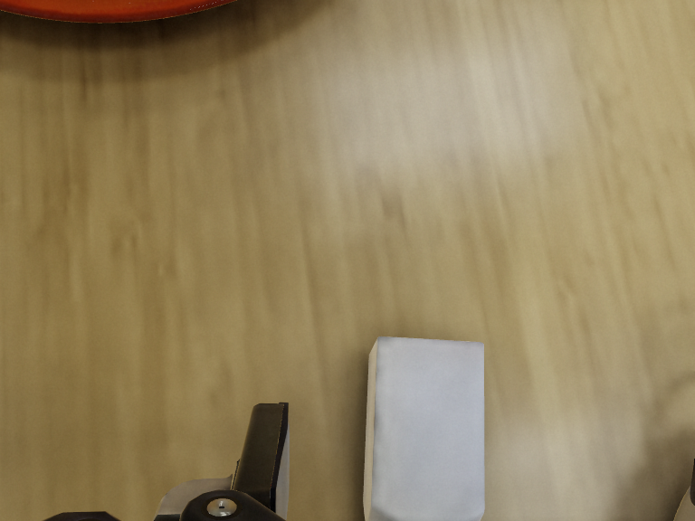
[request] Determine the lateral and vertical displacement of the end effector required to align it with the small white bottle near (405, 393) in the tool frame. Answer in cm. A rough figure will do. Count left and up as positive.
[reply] (1, -2)
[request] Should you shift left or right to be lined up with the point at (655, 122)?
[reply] right
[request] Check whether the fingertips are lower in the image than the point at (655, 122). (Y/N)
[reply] Y
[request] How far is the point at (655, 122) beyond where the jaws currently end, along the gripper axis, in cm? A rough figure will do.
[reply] 15
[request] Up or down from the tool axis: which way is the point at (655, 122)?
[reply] up
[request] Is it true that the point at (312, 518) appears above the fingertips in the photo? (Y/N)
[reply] N
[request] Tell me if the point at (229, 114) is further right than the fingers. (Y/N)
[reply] N
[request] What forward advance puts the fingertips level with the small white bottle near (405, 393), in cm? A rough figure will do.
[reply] 6
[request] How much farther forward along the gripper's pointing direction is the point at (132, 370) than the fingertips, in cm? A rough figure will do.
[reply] 9
